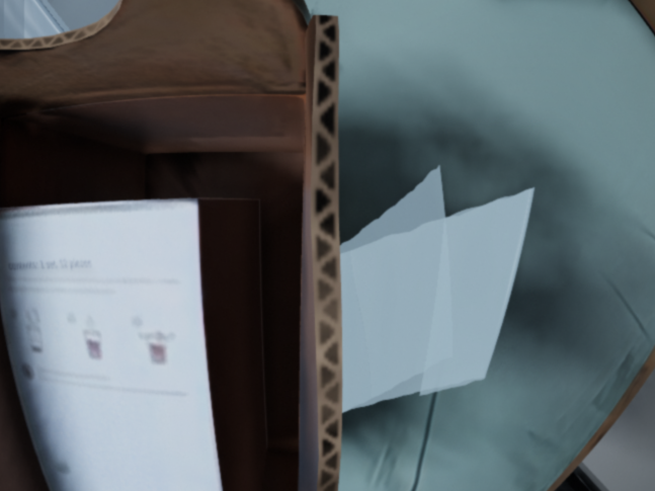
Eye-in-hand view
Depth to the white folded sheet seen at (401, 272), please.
0.237 meters
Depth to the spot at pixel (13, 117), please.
0.100 meters
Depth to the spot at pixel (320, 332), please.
0.053 meters
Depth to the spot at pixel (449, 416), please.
0.267 meters
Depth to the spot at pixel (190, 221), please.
0.098 meters
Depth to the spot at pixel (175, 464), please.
0.105 meters
